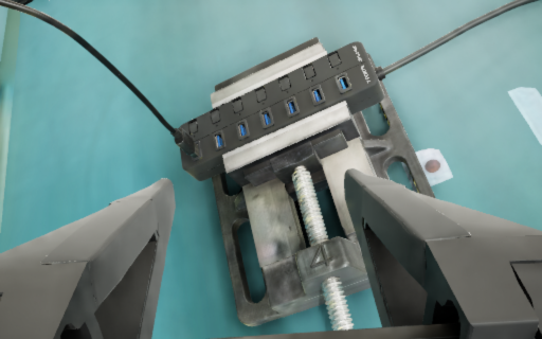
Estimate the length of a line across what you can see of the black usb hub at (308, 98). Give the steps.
Real size ≈ 16.8 cm
Endpoints: (181, 160), (379, 65)
Size in pixels = √((379 − 181)² + (160 − 65)²) = 220 px
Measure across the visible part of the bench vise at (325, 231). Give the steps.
Real size ≈ 12.8 cm
Endpoints: (278, 130), (354, 293)
Size in pixels = √((354 − 278)² + (293 − 130)²) = 180 px
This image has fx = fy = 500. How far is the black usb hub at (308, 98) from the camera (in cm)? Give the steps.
Distance = focal length × real size ÷ size in pixels = 500 × 16.8 ÷ 220 = 38.2 cm
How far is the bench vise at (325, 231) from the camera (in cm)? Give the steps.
Distance = focal length × real size ÷ size in pixels = 500 × 12.8 ÷ 180 = 35.6 cm
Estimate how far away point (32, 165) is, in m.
0.56
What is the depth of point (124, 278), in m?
0.14
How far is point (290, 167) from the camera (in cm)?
36.2
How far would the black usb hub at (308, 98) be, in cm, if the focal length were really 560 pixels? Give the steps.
Distance = focal length × real size ÷ size in pixels = 560 × 16.8 ÷ 220 = 42.8 cm
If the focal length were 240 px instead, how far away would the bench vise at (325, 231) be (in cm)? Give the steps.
Distance = focal length × real size ÷ size in pixels = 240 × 12.8 ÷ 180 = 17.1 cm
